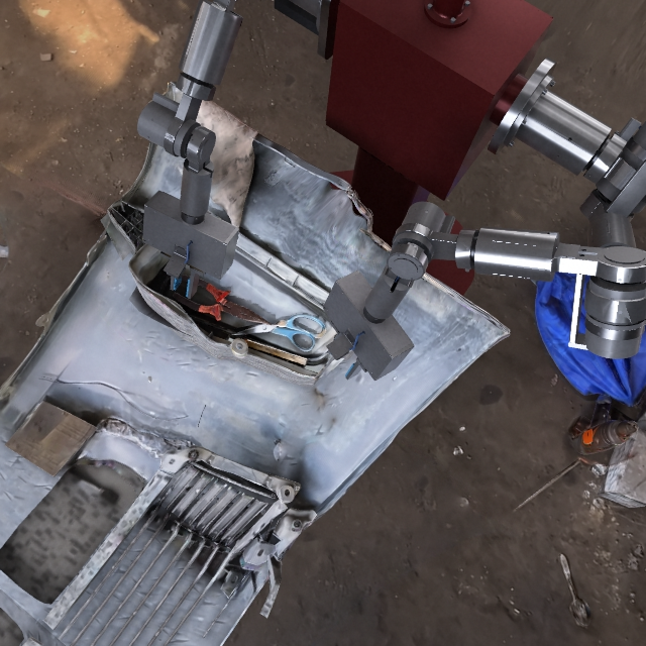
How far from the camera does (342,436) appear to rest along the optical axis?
1270mm

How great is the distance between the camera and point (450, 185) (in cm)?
112.6

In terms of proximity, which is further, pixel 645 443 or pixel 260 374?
pixel 645 443

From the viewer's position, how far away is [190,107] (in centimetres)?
89.6

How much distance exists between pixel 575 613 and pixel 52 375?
1.479m

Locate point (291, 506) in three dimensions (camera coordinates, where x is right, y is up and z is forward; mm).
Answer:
(-61, -349, 1256)

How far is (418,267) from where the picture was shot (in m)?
0.833

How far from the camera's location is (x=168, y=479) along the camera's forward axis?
120.9 cm

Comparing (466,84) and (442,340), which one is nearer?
(466,84)

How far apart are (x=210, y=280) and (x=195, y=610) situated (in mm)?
609

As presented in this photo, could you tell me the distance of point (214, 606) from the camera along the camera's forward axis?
1193mm

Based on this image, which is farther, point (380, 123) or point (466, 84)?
point (380, 123)

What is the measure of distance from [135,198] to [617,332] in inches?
35.88

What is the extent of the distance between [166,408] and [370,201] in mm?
593

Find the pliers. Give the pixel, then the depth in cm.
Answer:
(227,309), 127.0 cm

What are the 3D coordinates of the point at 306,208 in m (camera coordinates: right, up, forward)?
(-0.030, 0.203, 1.171)

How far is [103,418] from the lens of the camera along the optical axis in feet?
4.301

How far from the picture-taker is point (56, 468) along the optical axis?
1263mm

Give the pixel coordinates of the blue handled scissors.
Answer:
(252,328)
